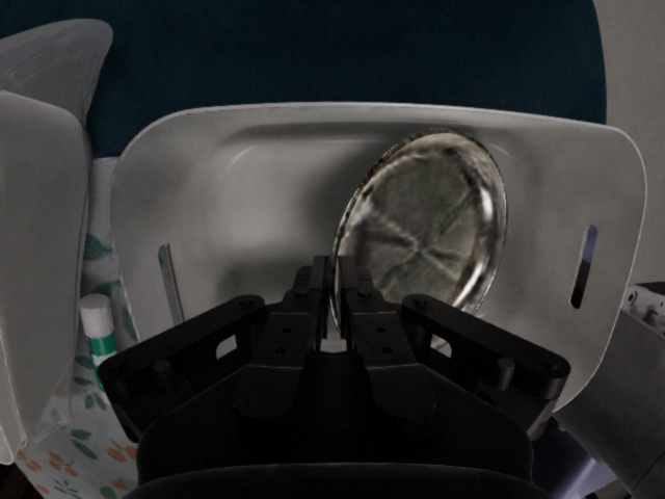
- Can you tell how far the plastic basin at pixel (19, 411) is from the camera in millimetres? Digits only.
= 132
- Which one is less deep in the scene, pixel (309, 126) or pixel (120, 186)?
= pixel (120, 186)
- How far is the plastic basin at pixel (19, 411) to pixel (120, 186) in millimetres? Digits only.
= 171
- Tell me how far it is between pixel (546, 374) and pixel (309, 126). Measure in millimetres. Digits only.
= 164
- How far is pixel (132, 213) to pixel (303, 224) in millimetres? Digits only.
= 110
- Please tell me the depth of pixel (111, 283) as seen from the camera. Measure in millimetres. Digits only.
= 211
